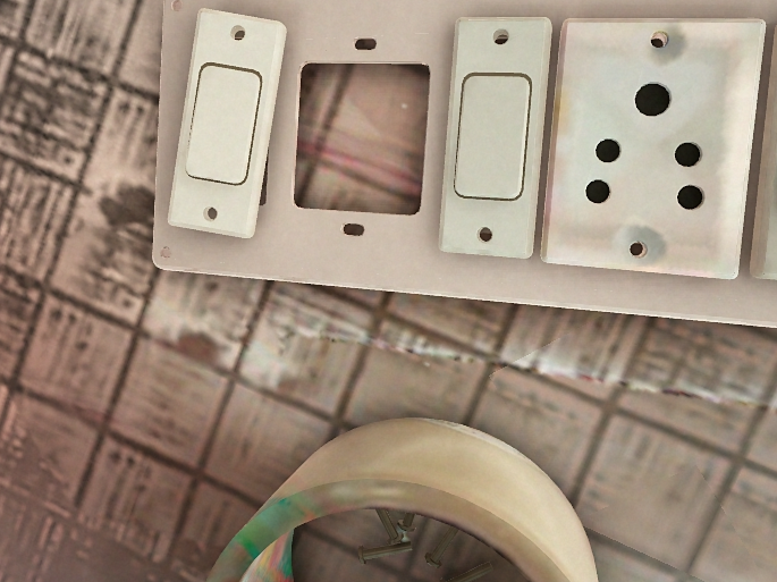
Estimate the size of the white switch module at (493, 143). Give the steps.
Actual size: about 5.6 cm
Edges: (484, 255), (504, 17)
Apparent size = sqrt((504 - 484)^2 + (255 - 17)^2) = 239 px
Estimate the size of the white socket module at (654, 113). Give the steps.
Actual size: about 5.6 cm
Edges: (640, 271), (663, 18)
Apparent size = sqrt((663 - 640)^2 + (271 - 18)^2) = 254 px
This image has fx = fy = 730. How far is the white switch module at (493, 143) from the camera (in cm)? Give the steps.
Depth = focal length * actual size / apparent size = 730 * 5.6 / 239 = 17.1 cm
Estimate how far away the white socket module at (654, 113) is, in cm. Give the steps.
Depth = focal length * actual size / apparent size = 730 * 5.6 / 254 = 16.1 cm
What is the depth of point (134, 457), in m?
0.22
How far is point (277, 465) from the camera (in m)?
0.21
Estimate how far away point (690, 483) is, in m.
0.19
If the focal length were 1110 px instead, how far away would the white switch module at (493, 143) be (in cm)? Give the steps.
Depth = focal length * actual size / apparent size = 1110 * 5.6 / 239 = 26.0 cm
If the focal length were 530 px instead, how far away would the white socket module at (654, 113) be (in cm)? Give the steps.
Depth = focal length * actual size / apparent size = 530 * 5.6 / 254 = 11.7 cm
